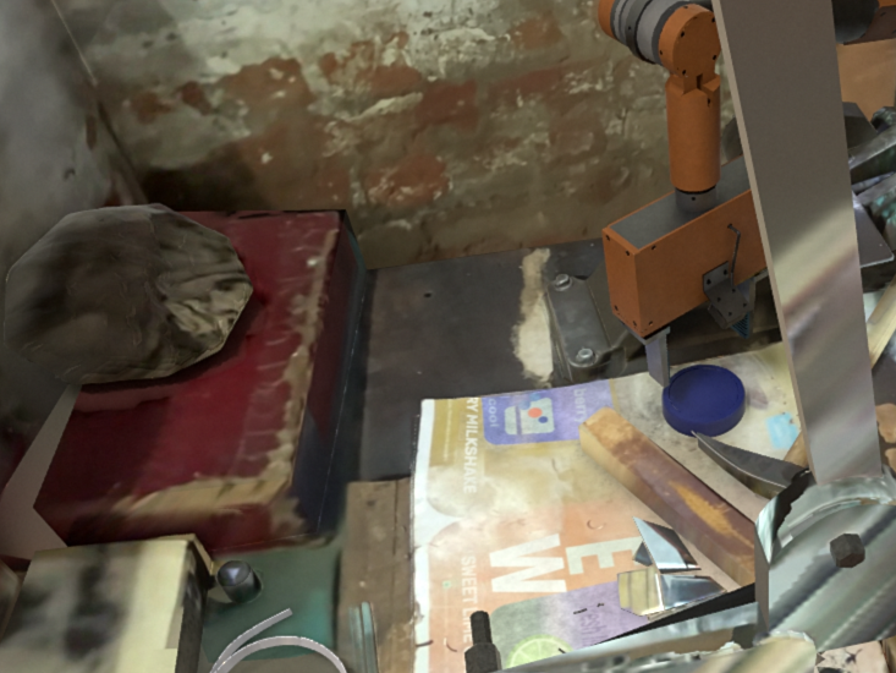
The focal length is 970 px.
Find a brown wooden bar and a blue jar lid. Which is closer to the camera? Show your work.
Brown wooden bar: at (712, 518), depth ≈ 83.5 cm
Blue jar lid: at (685, 403), depth ≈ 93.7 cm
Depths: 83.5 < 93.7
Answer: brown wooden bar
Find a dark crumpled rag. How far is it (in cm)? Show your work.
Pixel: (127, 300)
Edges: (4, 303), (251, 283)
Size in pixels = √((251 - 4)² + (303 - 283)²) = 248 px
Real size ≈ 24.8 cm
Depth = focal length × real size / size in pixels = 970 × 24.8 / 248 = 97.0 cm
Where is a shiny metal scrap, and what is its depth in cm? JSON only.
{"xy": [666, 554], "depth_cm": 85.0}
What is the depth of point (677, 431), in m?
0.942
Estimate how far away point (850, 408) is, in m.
0.412
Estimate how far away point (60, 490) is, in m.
0.860
